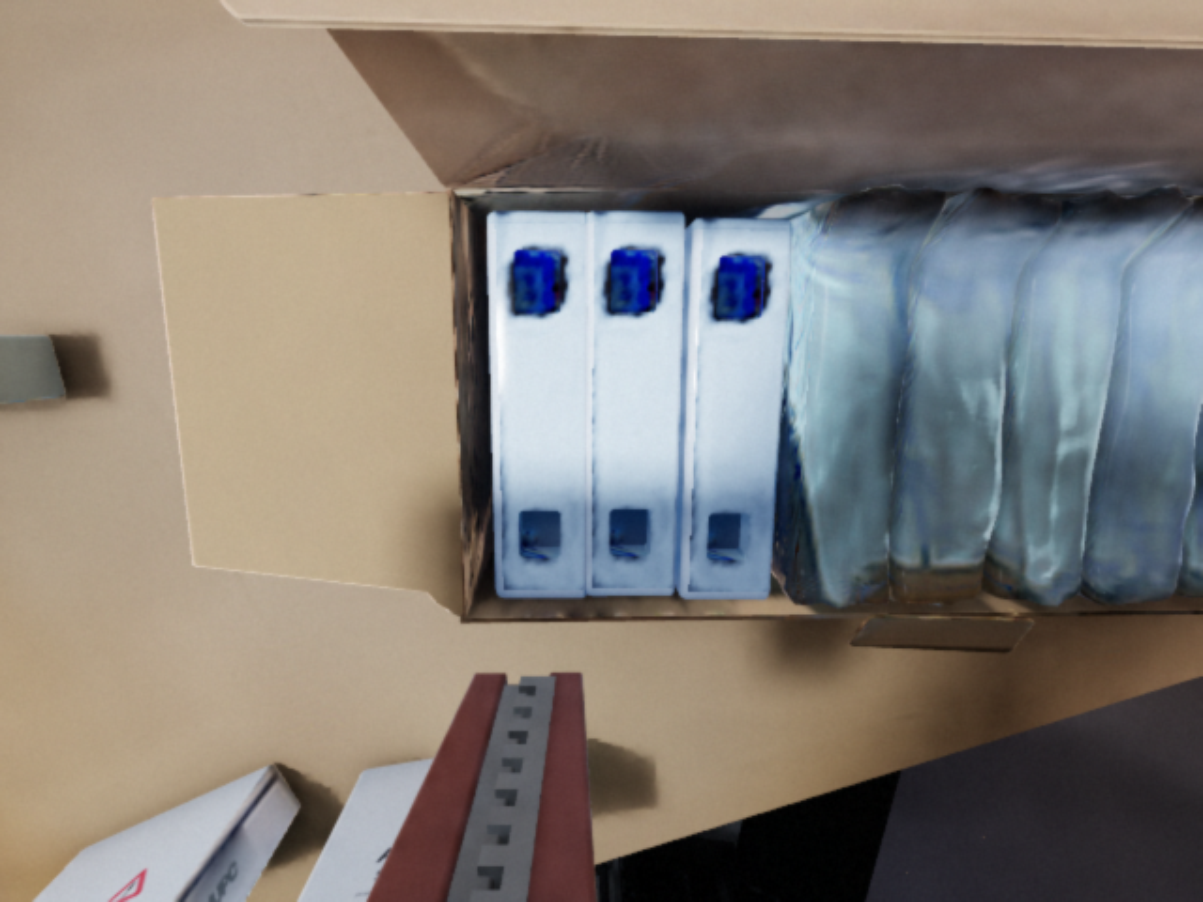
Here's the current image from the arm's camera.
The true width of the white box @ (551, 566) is 2 centimeters.
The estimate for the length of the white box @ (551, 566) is 8 centimeters.
